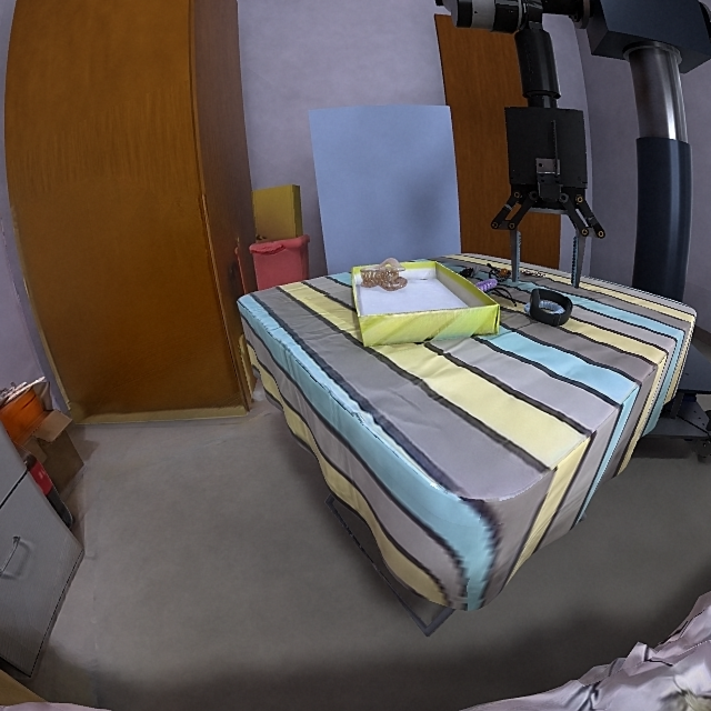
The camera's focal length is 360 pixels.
Taking 10 cm as the threshold, is the spot at x=564, y=402 beyond it from the camera?
Answer:
yes
Taking 30 cm as the threshold, is the shallow open box @ x=421, y=307 beyond it from the camera?
Answer:
yes
Taking 62 cm as the threshold, is the spot at x=463, y=408 beyond it from the camera?
Answer:
no
Taking 100 cm as the threshold, is the black fitness band @ x=553, y=298 beyond it from the camera?
Answer:
no
Taking 260 cm as the threshold, is the yellow box @ x=282, y=216 beyond it from the camera?
Answer:
no
Taking 90 cm as the threshold, is the spot at x=294, y=326 beyond it from the camera?
Answer:
no
depth from camera for the spot at x=29, y=394
Answer in centimetres.
Answer:
76.5
How far away from the viewer does the spot at x=401, y=218 sit (centimetres)?
Answer:
118.8
